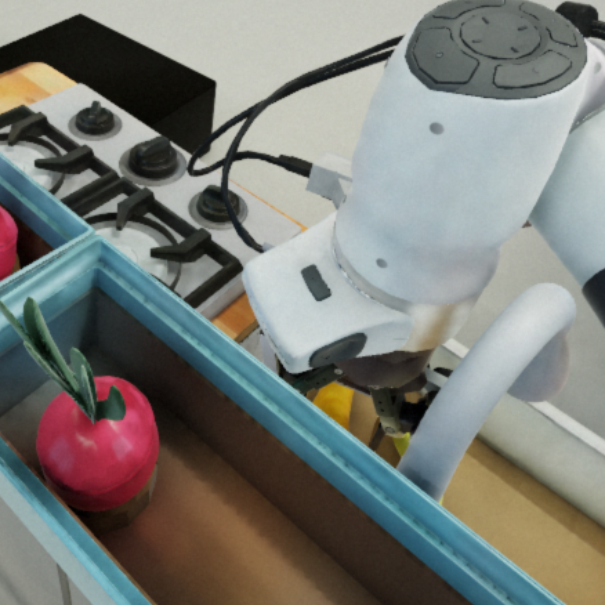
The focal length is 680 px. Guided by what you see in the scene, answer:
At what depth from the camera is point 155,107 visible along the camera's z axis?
1280mm

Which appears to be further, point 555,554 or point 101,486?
point 555,554

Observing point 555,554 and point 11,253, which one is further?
point 555,554

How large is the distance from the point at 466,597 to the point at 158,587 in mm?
119

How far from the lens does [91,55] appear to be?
136.0cm

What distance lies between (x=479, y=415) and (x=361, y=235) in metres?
0.108

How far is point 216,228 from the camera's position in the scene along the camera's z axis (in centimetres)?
55.4

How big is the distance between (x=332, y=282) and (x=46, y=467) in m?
0.162

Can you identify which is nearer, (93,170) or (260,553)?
(260,553)

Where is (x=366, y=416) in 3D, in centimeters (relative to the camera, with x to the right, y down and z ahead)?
(4.9, 8.4, 58.8)

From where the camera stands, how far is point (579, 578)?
0.542m

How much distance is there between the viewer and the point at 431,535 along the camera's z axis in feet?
0.913

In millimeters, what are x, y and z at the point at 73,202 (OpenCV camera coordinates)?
(-188, -85, 540)

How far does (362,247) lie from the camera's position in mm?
341

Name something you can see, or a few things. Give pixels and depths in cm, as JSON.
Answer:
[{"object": "sink faucet", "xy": [499, 362], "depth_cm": 26.4}, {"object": "red radish", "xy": [102, 434], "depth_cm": 27.0}]

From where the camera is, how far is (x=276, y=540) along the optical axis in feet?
1.047

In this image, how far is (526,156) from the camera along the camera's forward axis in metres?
0.270

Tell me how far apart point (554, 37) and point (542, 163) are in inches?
2.00
